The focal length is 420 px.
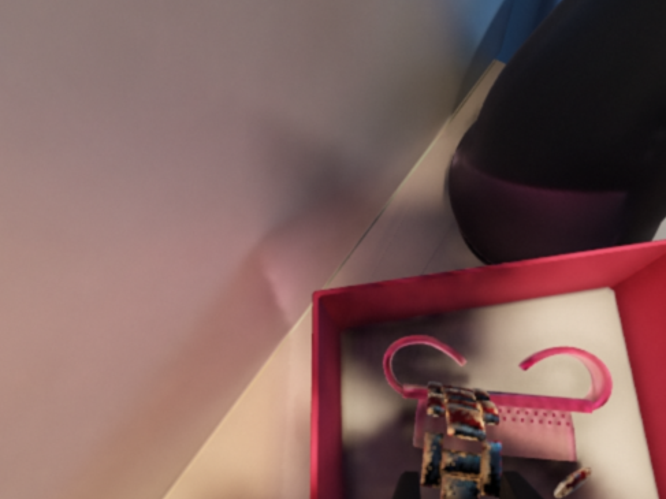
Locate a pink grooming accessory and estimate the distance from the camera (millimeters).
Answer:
(544,427), 118 millimeters

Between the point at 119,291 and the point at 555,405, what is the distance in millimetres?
117

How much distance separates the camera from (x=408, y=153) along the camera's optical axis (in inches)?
7.53

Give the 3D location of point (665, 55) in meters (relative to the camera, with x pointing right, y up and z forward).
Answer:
(0.079, 0.046, 0.087)

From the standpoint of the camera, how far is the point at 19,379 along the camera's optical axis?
85 mm

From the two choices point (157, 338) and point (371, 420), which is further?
point (371, 420)

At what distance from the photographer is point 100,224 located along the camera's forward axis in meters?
0.08

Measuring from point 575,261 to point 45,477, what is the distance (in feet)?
0.46

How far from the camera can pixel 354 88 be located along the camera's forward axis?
121 mm

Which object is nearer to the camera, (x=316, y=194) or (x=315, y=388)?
(x=315, y=388)

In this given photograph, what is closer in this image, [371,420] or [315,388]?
[315,388]

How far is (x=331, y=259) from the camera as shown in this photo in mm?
182

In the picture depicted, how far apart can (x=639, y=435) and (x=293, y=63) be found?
149 mm

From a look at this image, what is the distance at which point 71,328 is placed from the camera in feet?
0.29

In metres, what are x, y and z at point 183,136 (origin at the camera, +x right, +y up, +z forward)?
(-0.027, 0.021, 0.082)

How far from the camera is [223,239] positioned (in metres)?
0.11

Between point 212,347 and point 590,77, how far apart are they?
13.4 centimetres

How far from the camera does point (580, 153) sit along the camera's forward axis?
11.1 cm
